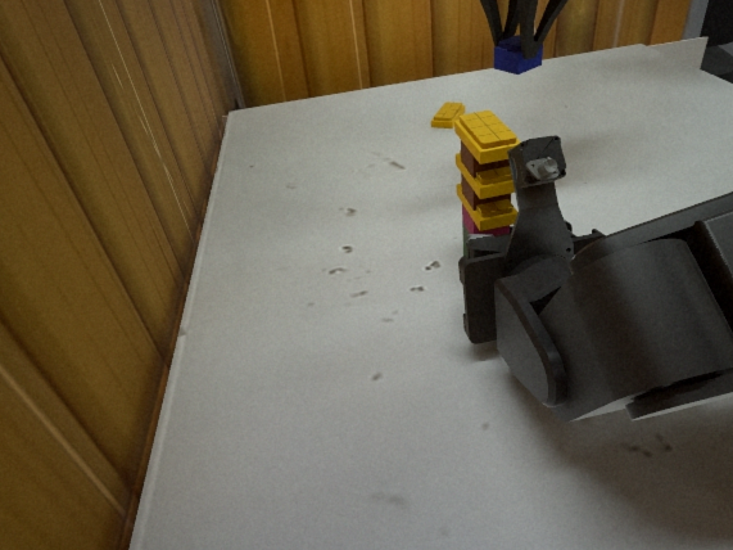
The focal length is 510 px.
For the point at (126, 472) and the blue square brick @ (508, 49), which is farther from the camera? Answer in JSON. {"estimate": "blue square brick @ (508, 49)"}
Is distance camera to the yellow flat brick @ (498, 216) smaller than 10 in? Answer in JSON. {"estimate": false}
Tell me the distance from the camera to the point at (702, 438). (in inches) No need to be exact. Answer in JSON. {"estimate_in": 12}
The point at (8, 61) — depth? (in inches) No need to be exact. Answer in JSON. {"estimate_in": 11}
Tell me how far it is between the yellow flat brick @ (498, 216) and the blue square brick @ (508, 49). (in inches) No need to be exact. Answer in JSON. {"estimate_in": 7}
ok so the point at (225, 177) and the point at (478, 199), which one is further away from the camera in this shot
Answer in JSON. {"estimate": "point at (225, 177)"}
What depth does the camera see the point at (344, 292) at? (in inches) No need to be exact. Answer in JSON. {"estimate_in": 18}
